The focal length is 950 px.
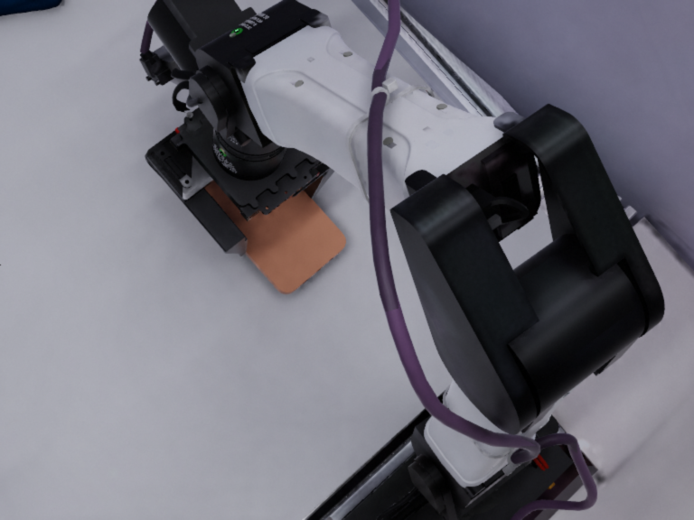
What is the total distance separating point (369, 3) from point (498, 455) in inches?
20.08

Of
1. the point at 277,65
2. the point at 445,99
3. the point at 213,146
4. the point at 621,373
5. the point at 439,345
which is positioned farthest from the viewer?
the point at 445,99

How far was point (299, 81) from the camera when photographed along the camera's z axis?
51.0 centimetres

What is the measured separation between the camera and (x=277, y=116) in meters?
0.535

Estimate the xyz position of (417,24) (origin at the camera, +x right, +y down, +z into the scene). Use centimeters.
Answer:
(6.8, -22.9, 92.0)

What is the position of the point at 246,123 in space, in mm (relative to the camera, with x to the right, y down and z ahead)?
(-61, -83, 575)

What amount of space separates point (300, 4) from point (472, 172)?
206 mm

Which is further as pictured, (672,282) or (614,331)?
(672,282)

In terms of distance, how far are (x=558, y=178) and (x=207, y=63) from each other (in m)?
0.253

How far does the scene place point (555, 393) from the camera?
428 mm

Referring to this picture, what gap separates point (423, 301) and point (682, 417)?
494mm

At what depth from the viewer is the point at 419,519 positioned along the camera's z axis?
0.779 m

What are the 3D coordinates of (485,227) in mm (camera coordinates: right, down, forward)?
(59, -14, 400)

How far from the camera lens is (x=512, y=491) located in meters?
0.805

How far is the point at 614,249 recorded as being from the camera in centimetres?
42.5

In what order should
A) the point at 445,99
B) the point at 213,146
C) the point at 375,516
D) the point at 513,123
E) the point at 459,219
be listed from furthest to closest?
1. the point at 445,99
2. the point at 375,516
3. the point at 213,146
4. the point at 513,123
5. the point at 459,219

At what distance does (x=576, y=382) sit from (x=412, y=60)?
0.537 m

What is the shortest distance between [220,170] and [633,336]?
38.4 centimetres

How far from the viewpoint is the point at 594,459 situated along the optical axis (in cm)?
82.0

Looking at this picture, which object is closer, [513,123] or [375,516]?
[513,123]

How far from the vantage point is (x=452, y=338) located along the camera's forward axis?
43.4 centimetres

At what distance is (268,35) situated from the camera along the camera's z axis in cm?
55.3

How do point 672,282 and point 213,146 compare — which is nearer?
point 213,146
